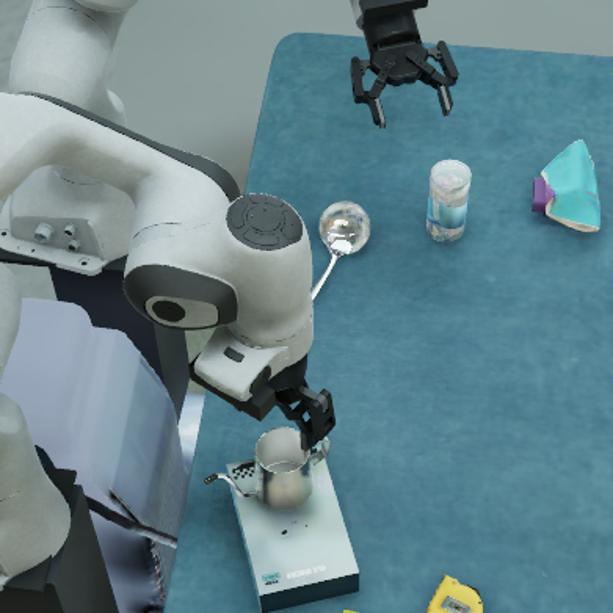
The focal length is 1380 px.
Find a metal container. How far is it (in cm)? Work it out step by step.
Pixel: (281, 474)
Endpoints: (257, 495), (279, 428)
Span in the image = √((279 - 257)² + (495 - 428)²) = 71 px
Physical span ≈ 8.7 cm
Distance from the camera = focal length · physical span / span in the image = 1380 · 8.7 / 71 = 169.1 cm
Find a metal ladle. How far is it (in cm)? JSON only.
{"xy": [334, 228], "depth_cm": 196.8}
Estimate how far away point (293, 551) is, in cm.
162.4
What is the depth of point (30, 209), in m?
1.906
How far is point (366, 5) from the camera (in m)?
1.865
